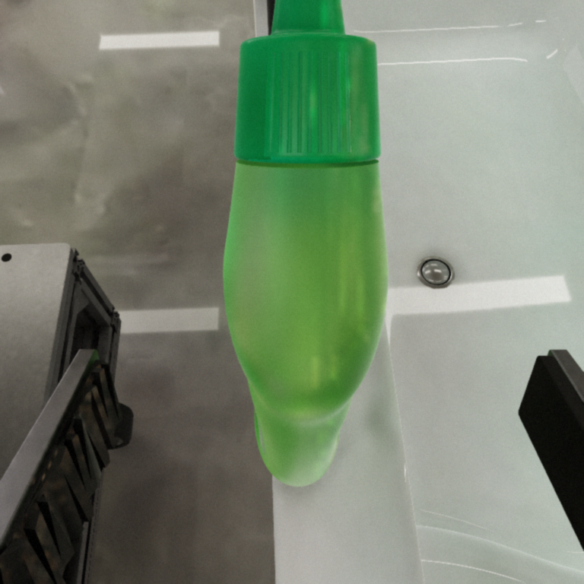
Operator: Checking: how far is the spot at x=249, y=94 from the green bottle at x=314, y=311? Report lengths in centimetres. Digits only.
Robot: 4.4
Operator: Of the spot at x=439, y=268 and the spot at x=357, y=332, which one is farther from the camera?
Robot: spot at x=439, y=268
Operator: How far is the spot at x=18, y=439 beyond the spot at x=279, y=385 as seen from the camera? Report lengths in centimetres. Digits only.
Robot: 30.4
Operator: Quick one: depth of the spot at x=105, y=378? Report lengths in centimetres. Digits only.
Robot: 11.3
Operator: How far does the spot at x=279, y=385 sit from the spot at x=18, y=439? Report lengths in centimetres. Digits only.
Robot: 38.7
